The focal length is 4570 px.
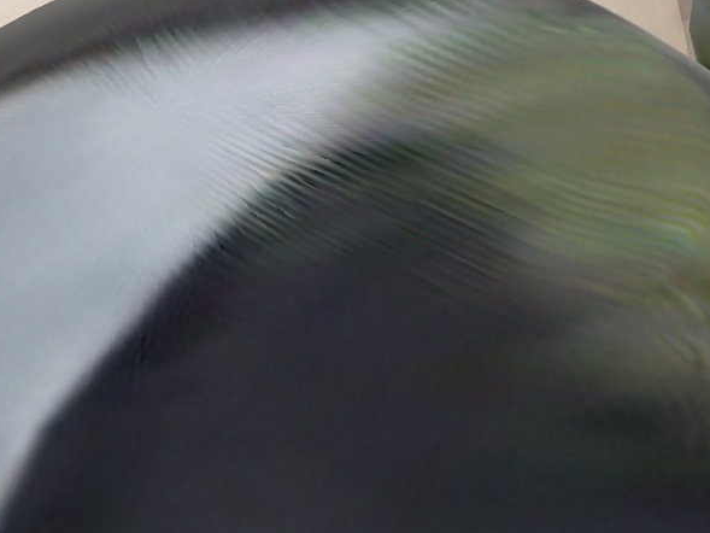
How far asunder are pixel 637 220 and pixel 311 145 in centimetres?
4.5

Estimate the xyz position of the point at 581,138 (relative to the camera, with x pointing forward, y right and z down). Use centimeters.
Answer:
(57.3, 2.8, -1.6)

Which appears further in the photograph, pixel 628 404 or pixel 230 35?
pixel 230 35

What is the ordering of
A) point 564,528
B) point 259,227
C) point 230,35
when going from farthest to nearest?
1. point 230,35
2. point 259,227
3. point 564,528

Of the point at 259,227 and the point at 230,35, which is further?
the point at 230,35

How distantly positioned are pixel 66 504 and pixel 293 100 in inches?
3.01

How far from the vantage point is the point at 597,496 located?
1.725 ft

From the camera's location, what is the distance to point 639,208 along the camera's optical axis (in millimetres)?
559

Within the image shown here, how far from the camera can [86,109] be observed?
1.965ft

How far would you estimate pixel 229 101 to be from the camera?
1.933ft

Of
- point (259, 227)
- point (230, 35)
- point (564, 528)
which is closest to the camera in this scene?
point (564, 528)

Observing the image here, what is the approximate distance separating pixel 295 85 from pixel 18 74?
47mm

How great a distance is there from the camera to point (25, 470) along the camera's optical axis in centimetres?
54.1

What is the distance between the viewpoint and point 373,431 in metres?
0.529

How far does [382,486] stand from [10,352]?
0.189ft

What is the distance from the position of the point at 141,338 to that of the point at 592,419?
58 millimetres

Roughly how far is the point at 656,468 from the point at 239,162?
0.252 ft

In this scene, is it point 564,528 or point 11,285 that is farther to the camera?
point 11,285

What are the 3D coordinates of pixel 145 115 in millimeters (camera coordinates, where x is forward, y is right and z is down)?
(590, -27, -20)

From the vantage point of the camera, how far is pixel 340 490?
1.723ft

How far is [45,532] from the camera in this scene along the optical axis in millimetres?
534

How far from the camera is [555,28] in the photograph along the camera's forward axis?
1.983 feet

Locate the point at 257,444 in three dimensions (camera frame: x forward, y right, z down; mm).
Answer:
(531, -11, 21)
